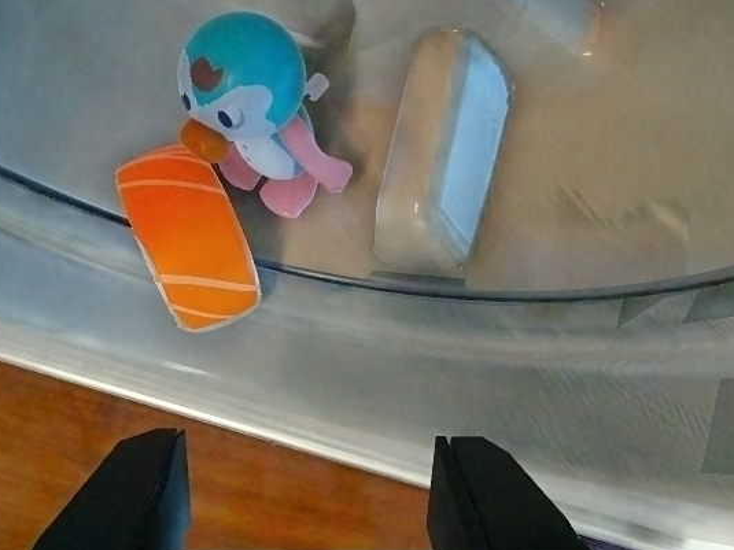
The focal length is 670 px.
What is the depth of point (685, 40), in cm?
16.8
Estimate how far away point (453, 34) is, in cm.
19.5
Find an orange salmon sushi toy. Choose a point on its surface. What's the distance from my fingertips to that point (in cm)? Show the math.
Where the fingertips would meet: pixel (309, 473), depth ≈ 14.0 cm
Orange salmon sushi toy: pixel (173, 221), depth ≈ 18.7 cm
Ahead = object depth - fingertip depth = 18.7 - 14.0 = 4.7 cm
Right of the fingertips ≈ -3.8 cm
Down from the fingertips ≈ -5.4 cm
Straight-line distance = √(ahead² + right² + down²) = √(4.7² + (-3.8)² + (-5.4)²) = 8.1 cm
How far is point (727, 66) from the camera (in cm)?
15.3
